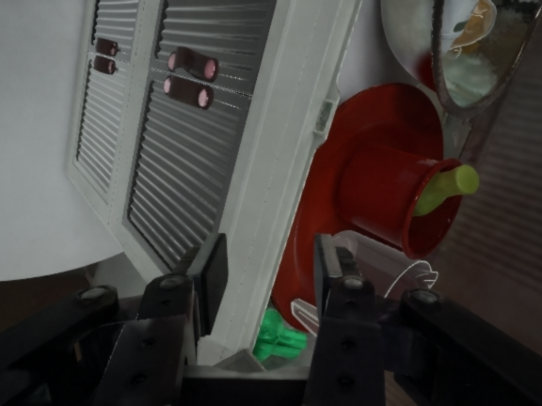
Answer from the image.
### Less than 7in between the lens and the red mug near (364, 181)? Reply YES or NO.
NO

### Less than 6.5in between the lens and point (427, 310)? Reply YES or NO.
YES

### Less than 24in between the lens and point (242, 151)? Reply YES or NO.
YES

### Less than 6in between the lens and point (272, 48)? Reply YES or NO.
NO

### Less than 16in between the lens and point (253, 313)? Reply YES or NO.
YES

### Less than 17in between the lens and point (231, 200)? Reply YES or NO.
YES

